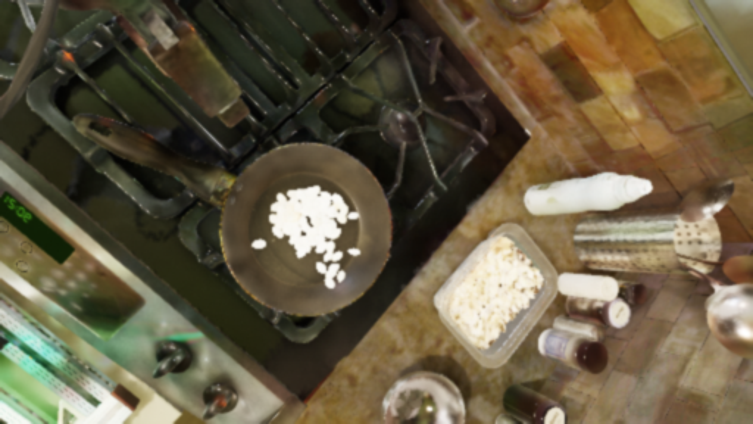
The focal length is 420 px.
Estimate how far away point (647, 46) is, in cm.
52.1
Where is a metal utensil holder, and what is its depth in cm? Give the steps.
Pixel: (593, 239)
Edge pixels: (647, 209), (647, 272)
Apparent size = 272 - 209 = 63 px
Actual size ≈ 9.6 cm
Distance = focal length * actual size / apparent size = 420 * 9.6 / 63 = 64.0 cm
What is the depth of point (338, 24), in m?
0.565
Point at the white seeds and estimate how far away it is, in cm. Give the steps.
Pixel: (284, 218)
Edge pixels: (303, 255), (312, 187)
Apparent size = sqrt((312 - 303)^2 + (255 - 187)^2) = 69 px
Actual size ≈ 8.6 cm
Distance = focal length * actual size / apparent size = 420 * 8.6 / 69 = 52.3 cm
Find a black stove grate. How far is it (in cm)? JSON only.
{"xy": [408, 28], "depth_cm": 62.9}
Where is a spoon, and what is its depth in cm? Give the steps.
Pixel: (721, 189)
Edge pixels: (695, 187), (715, 213)
Apparent size = sqrt((715 - 695)^2 + (213 - 187)^2) = 33 px
Actual size ≈ 4.4 cm
Distance = focal length * actual size / apparent size = 420 * 4.4 / 33 = 56.0 cm
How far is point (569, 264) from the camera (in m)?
0.743
